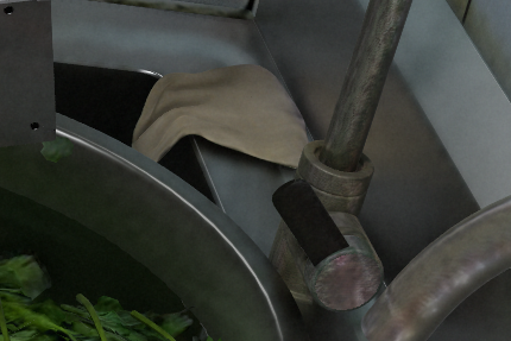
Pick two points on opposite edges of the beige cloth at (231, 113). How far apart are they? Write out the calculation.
True span ≈ 10.4 cm
Edge pixels: (142, 110), (302, 117)
Apparent span = √((302 − 142)² + (117 − 110)²) = 160 px
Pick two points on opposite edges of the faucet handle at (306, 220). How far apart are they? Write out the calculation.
True span ≈ 2.3 cm
Edge pixels: (291, 231), (325, 209)
Apparent span = √((325 − 291)² + (231 − 209)²) = 40 px
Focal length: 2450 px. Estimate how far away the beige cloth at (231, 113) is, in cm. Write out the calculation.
Distance from the camera = focal length × true span ÷ apparent span = 2450 × 10.4 ÷ 160 = 159.2 cm
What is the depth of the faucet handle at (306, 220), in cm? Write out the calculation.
Distance from the camera = focal length × true span ÷ apparent span = 2450 × 2.3 ÷ 40 = 140.9 cm
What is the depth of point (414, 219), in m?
1.40
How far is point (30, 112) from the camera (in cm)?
112.4
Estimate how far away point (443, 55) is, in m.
1.44
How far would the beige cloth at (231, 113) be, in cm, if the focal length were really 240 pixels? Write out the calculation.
Distance from the camera = focal length × true span ÷ apparent span = 240 × 10.4 ÷ 160 = 15.6 cm
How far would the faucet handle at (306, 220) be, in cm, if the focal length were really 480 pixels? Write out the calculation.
Distance from the camera = focal length × true span ÷ apparent span = 480 × 2.3 ÷ 40 = 27.6 cm
